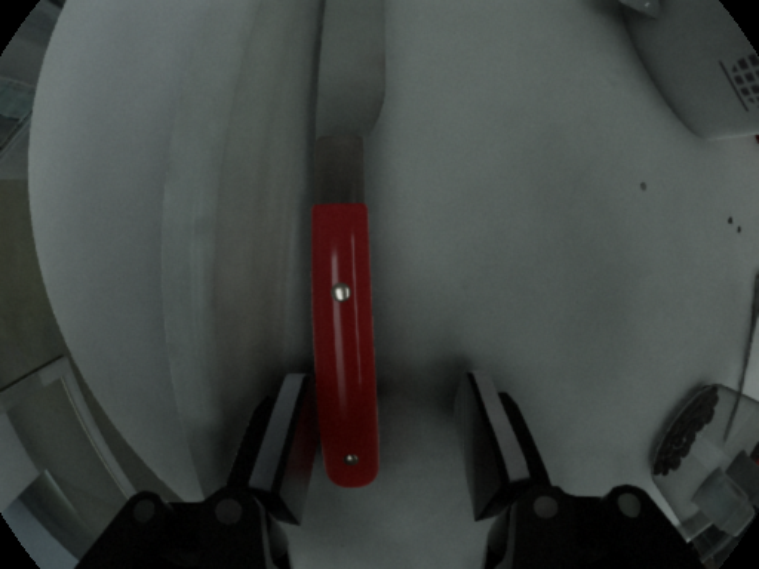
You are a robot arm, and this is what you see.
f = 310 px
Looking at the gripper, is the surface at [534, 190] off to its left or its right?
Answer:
To center on the surface at [534, 190], the arm must translate right.
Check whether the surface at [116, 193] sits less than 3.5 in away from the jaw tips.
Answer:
Nope.
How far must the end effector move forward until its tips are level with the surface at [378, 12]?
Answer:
The surface at [378, 12] lies ahead of the gripper tips, along the gripper axis, by 2.9 cm.
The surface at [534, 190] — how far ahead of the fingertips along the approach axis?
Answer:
Looking down the gripper's axis, the fingertips are behind the surface at [534, 190] by 1.7 cm.
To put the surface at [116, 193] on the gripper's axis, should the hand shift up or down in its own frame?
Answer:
To aim directly at the surface at [116, 193], the end effector must shift, in its own frame, up.
